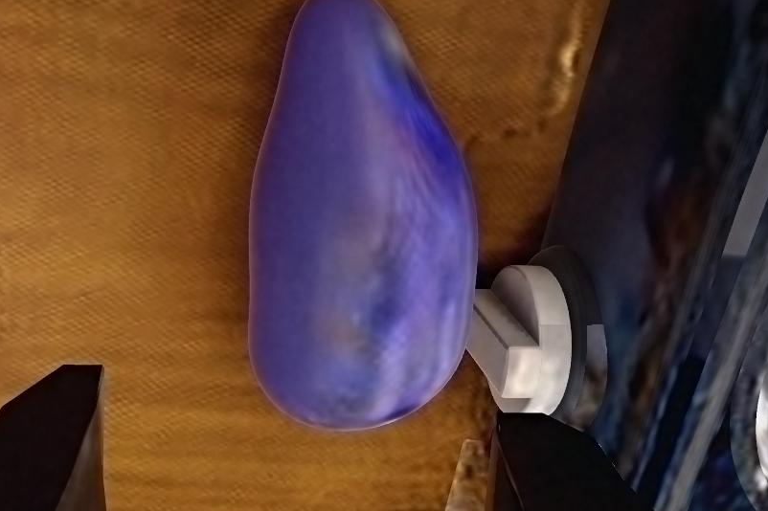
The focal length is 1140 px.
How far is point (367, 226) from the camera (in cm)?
17.2
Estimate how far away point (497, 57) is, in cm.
20.3
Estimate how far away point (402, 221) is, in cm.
17.2
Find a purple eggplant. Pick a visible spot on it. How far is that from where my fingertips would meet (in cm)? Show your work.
Where the fingertips would meet: pixel (298, 468), depth ≈ 15.0 cm
Purple eggplant: pixel (340, 335), depth ≈ 17.8 cm
Ahead = object depth − fingertip depth = 17.8 − 15.0 = 2.8 cm
Right of the fingertips ≈ 0.6 cm
Down from the fingertips ≈ -1.4 cm
Distance = √(ahead² + right² + down²) = √(2.8² + 0.6² + (-1.4)²) = 3.2 cm
